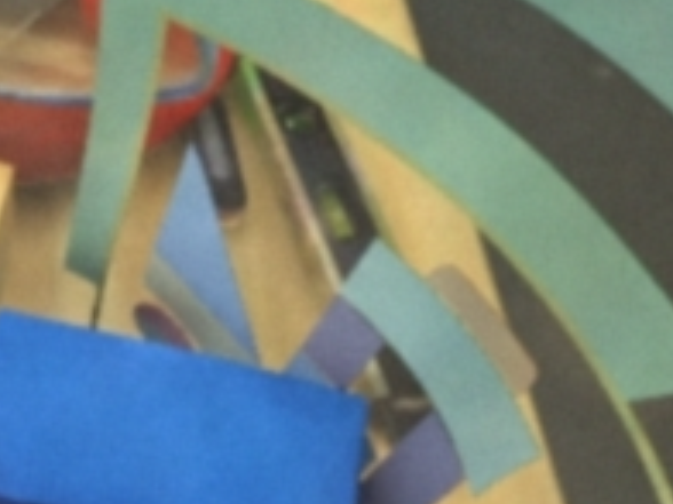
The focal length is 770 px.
The distance from the camera to the surface at <15, 354> is 5.4 in.
From the lens, the surface at <200, 372> is about 5.8 in away.
The surface at <152, 485> is at a depth of 5.3 in.
The distance from the camera to the surface at <211, 344> comes out to 7.1 in.
The surface at <410, 303> sits 5.6 in from the camera.
